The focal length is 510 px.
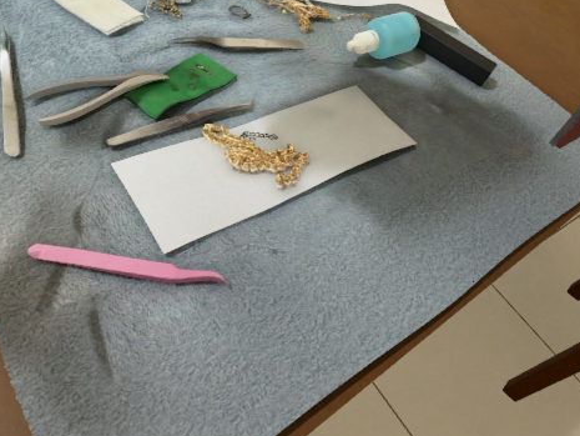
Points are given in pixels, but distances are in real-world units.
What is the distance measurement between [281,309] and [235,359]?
0.136 ft

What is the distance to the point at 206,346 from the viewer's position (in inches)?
10.96

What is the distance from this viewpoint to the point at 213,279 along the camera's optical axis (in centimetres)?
29.8

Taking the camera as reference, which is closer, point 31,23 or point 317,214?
point 317,214

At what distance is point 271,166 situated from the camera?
357 millimetres

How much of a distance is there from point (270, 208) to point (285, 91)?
12.4cm

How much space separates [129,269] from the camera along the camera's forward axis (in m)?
0.286

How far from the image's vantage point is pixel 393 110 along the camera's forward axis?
440 millimetres

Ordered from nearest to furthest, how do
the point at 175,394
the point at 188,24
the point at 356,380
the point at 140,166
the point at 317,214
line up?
the point at 175,394 < the point at 356,380 < the point at 140,166 < the point at 317,214 < the point at 188,24

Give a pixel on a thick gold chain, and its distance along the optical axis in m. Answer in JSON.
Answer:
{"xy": [273, 163], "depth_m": 0.362}

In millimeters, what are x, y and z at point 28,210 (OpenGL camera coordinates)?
(-156, 4, -298)

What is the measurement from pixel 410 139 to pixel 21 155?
286 millimetres

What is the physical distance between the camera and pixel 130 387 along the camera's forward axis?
0.258 metres

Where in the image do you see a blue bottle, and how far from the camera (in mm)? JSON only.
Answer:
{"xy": [404, 28], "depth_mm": 454}

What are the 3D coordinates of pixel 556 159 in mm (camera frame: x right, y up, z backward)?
(233, 51, -456)

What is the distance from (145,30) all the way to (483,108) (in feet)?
1.005

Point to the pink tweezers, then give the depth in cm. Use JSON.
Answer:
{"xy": [121, 261], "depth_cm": 28.8}

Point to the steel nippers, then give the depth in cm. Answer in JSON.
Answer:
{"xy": [139, 79], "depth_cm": 37.1}

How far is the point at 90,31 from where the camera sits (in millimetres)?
395

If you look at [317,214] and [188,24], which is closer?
[317,214]

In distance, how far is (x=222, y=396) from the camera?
0.875 ft
